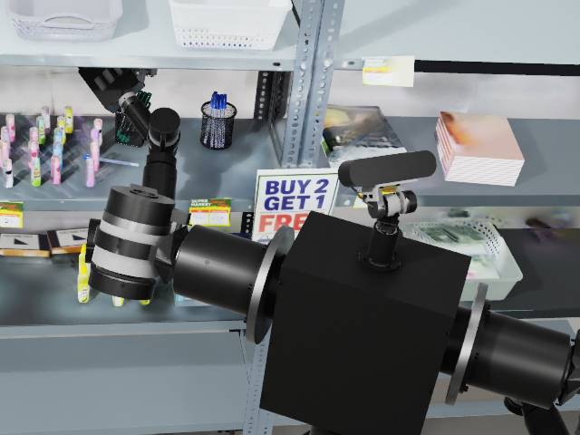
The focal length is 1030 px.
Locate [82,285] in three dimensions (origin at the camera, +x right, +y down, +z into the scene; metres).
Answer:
(-0.544, 0.177, 2.686)

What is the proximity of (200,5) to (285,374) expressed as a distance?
2.735ft

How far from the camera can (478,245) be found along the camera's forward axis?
3.080 m

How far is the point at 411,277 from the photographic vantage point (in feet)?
5.590

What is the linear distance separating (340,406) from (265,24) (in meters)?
0.882

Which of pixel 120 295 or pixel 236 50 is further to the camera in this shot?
pixel 236 50

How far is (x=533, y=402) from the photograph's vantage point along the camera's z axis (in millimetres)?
1720

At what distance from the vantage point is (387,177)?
5.361 ft

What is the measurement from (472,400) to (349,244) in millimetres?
1564

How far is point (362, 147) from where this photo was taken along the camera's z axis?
264.7cm

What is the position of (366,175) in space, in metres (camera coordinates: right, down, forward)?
(0.121, -0.067, 1.619)

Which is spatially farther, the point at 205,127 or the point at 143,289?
the point at 205,127

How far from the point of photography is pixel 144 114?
2.419 m

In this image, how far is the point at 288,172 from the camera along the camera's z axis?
8.119 feet

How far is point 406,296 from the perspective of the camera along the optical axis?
65.44 inches

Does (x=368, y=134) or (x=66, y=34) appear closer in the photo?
(x=66, y=34)

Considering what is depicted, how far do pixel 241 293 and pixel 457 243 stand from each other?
144.4 cm
